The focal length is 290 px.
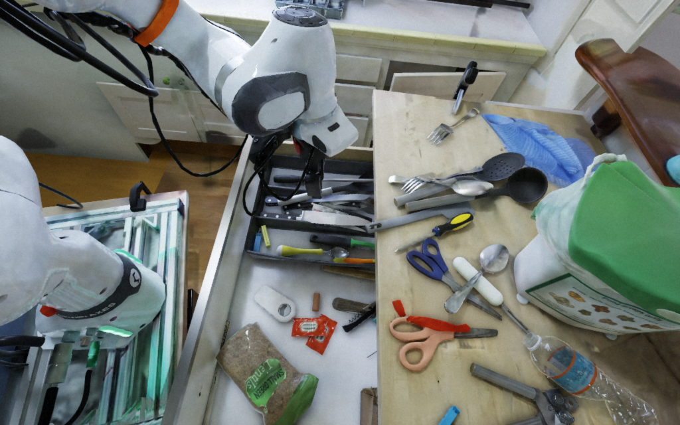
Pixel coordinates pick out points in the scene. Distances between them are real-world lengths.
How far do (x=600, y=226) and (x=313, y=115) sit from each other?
431 mm

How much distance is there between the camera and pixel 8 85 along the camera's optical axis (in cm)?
133.9

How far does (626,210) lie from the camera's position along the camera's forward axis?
15.97 inches

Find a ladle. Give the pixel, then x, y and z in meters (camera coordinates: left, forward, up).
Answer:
(518, 186), at (-0.432, 0.709, 0.063)

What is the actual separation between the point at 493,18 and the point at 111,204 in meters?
1.524

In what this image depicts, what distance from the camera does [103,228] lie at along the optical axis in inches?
27.90

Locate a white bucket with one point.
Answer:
(624,218)

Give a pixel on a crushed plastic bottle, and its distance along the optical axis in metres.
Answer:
[550, 358], 0.465 metres

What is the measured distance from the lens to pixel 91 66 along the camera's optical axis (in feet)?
4.093

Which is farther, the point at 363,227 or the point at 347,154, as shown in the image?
the point at 347,154

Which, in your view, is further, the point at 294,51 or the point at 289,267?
the point at 289,267

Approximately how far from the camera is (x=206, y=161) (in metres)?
1.808

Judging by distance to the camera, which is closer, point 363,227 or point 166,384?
point 166,384

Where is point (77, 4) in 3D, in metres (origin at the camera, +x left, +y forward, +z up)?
(0.198, 0.221, 0.156)

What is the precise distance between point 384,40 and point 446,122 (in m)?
0.502

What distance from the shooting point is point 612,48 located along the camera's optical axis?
822 mm

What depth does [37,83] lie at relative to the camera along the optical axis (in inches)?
52.18

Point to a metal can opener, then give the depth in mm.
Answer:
(561, 416), 449 mm

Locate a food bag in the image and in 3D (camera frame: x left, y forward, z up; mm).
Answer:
(293, 394), at (90, 568, -352)

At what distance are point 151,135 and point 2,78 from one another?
0.594 meters

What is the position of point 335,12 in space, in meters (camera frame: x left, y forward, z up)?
(0.018, 1.069, 0.729)

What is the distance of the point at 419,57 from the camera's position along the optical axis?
45.92 inches
